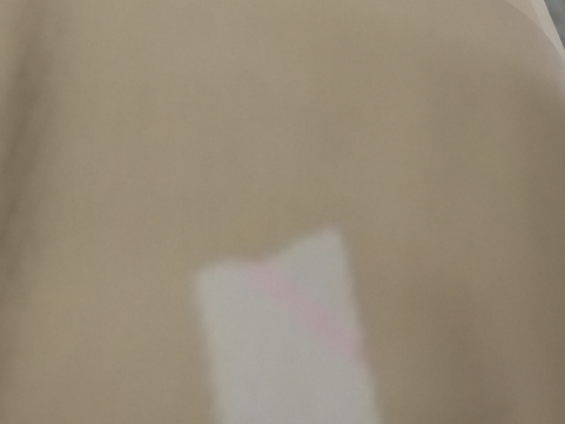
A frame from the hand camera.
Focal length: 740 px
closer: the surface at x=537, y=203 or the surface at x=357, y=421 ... surface at x=357, y=421
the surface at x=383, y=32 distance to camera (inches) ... 4.1
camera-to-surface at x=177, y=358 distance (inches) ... 3.2
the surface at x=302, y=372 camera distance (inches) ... 3.3
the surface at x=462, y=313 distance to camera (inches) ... 3.7
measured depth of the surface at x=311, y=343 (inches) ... 3.3
